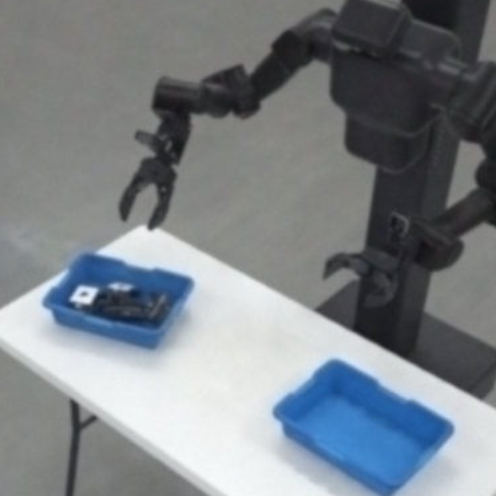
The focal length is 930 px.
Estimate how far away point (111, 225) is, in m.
3.952
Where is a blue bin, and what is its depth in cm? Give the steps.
Pixel: (385, 437)
Edge pixels: (300, 385), (425, 464)
Apparent span = √((425 - 300)² + (464 - 385)²) = 148 px
Real span ≈ 31.6 cm
Depth = focal length · real span / apparent span = 930 · 31.6 / 148 = 198.6 cm
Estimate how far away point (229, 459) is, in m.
1.973
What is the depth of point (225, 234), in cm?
389.1
